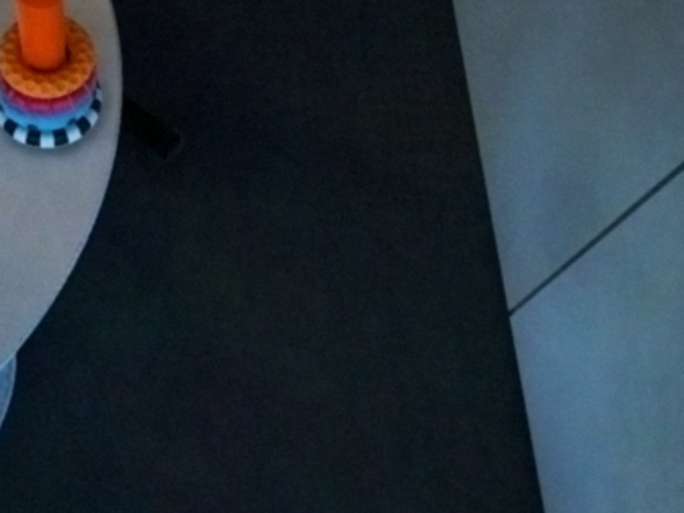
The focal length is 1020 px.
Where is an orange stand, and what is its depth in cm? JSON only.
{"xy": [42, 6], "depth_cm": 84.6}
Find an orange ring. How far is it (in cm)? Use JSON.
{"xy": [8, 58], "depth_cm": 92.4}
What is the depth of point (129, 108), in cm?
206.8
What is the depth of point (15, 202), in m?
0.969
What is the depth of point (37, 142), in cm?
97.9
